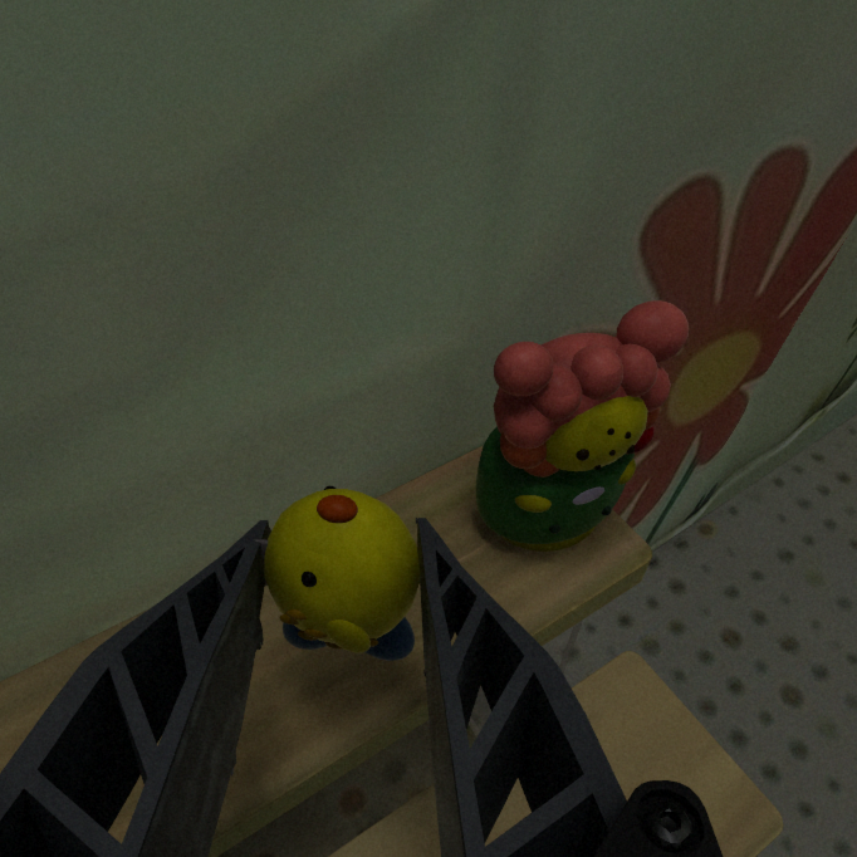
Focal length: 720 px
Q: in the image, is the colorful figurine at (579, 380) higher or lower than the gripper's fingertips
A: Higher.
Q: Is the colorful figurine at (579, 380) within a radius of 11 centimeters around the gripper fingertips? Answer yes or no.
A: Yes.
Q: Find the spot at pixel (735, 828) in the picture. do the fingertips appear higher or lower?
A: Higher.
